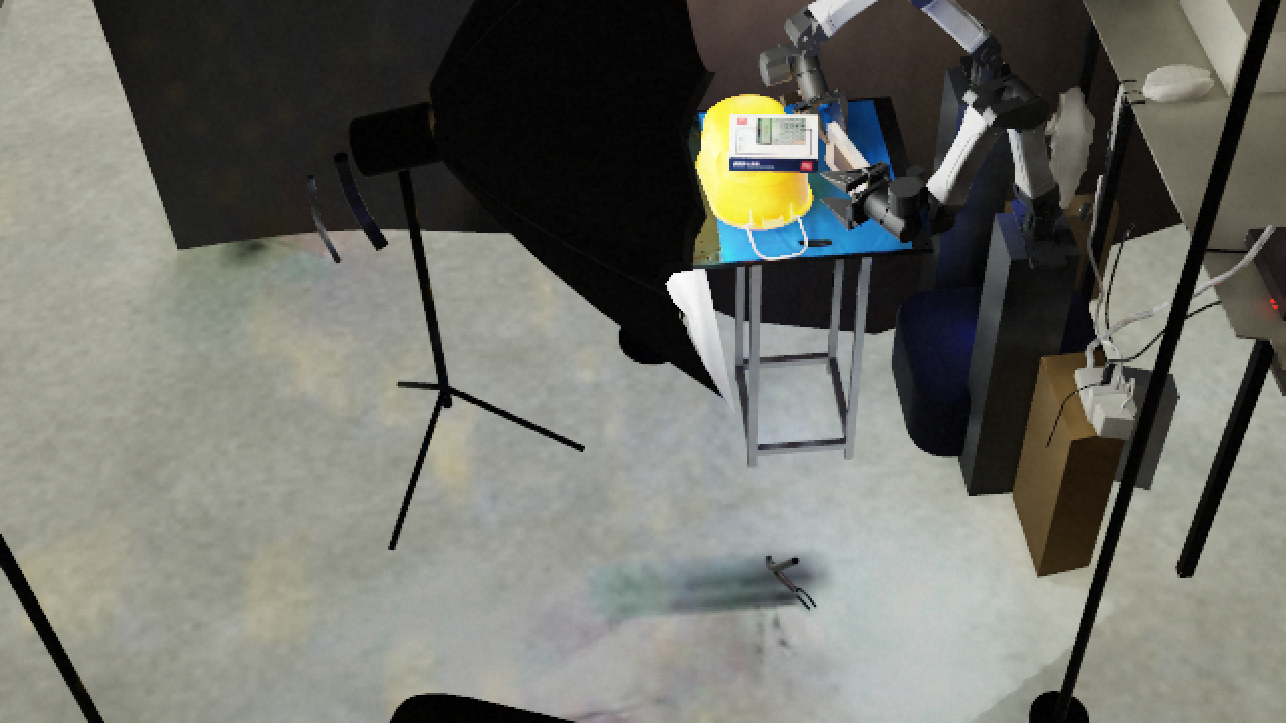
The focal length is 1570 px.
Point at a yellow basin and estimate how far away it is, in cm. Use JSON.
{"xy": [760, 197], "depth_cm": 313.9}
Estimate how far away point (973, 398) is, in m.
3.517
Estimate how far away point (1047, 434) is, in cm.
330.0
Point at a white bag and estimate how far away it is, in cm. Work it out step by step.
Position in the image: (1182, 81)
Endpoints: (1143, 88), (1209, 79)
Size in the image = √((1209 - 1143)² + (88 - 79)²) = 67 px
Real size ≈ 14.5 cm
Distance = focal length · real size / size in the image = 1570 · 14.5 / 67 = 339.8 cm
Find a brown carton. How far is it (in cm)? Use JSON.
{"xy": [1055, 531], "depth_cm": 336.2}
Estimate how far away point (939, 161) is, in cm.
369.1
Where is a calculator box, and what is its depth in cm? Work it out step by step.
Position in the image: (782, 149)
Endpoints: (729, 143), (817, 143)
Size in the image = 817 - 729 = 88 px
Real size ≈ 17.3 cm
Distance = focal length · real size / size in the image = 1570 · 17.3 / 88 = 308.6 cm
